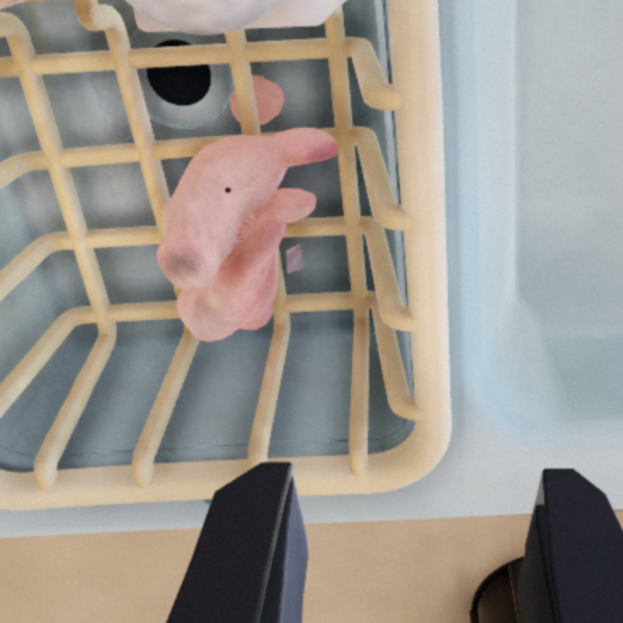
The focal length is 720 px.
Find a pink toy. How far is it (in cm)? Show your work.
Pixel: (233, 270)
Endpoints: (169, 198), (279, 242)
Size in the image = √((279 - 169)² + (242 - 198)²) = 118 px
True size ≈ 3.0 cm
Depth = focal length · true size / size in the image = 720 · 3.0 / 118 = 18.3 cm
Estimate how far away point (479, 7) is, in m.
0.14
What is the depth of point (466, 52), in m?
0.14
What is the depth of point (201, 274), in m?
0.17
